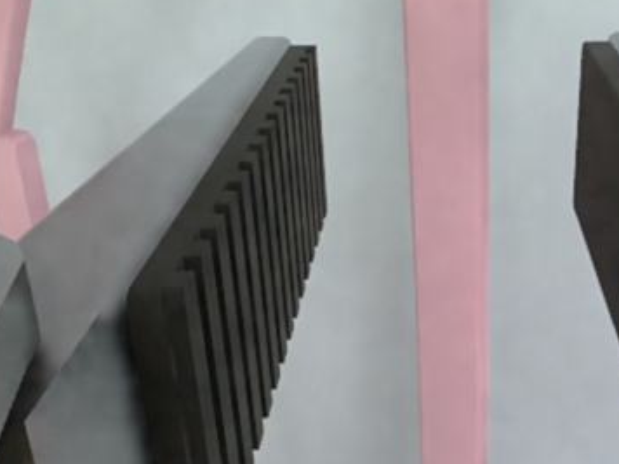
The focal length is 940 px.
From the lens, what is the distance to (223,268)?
62mm

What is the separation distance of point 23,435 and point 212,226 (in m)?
0.023

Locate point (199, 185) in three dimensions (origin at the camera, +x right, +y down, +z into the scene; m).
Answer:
(-0.007, -0.003, 0.067)

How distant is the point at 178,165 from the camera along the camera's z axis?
0.069 meters

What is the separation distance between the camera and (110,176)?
0.221 ft

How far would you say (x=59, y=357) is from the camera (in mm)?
44

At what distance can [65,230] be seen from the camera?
2.31 inches

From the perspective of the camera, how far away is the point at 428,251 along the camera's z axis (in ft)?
0.381

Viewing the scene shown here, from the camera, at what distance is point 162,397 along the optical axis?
0.178 feet

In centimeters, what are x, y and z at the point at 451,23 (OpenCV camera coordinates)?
(1.6, -2.3, 10.4)

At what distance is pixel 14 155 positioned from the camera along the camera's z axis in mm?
137

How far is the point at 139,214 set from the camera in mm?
60

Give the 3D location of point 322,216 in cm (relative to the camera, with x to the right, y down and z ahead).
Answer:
(0.2, -0.2, 11.1)

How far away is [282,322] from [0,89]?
6.9 cm
